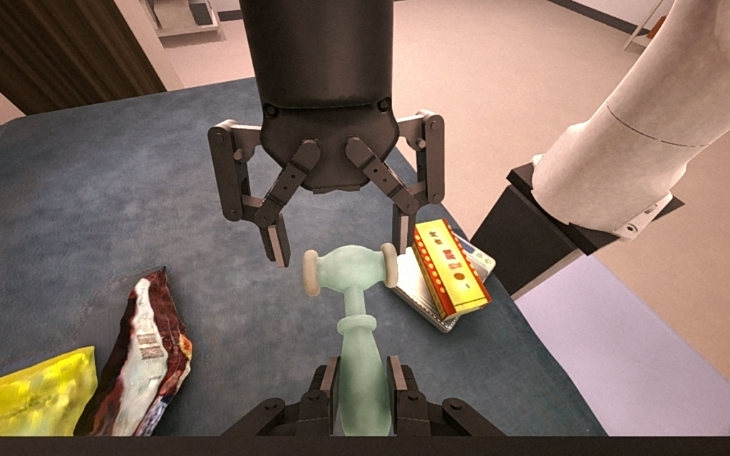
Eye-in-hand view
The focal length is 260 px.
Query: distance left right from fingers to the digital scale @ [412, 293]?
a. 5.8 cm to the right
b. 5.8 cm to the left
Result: a
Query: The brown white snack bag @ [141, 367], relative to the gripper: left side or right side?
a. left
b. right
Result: a
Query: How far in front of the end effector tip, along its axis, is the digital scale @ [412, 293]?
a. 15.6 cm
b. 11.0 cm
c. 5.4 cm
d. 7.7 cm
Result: a
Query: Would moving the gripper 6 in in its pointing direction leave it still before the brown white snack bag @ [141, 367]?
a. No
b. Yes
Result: a
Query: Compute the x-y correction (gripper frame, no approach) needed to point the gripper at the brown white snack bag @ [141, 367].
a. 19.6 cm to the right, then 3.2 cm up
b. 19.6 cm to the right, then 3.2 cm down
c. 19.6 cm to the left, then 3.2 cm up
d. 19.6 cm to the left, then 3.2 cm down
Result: d
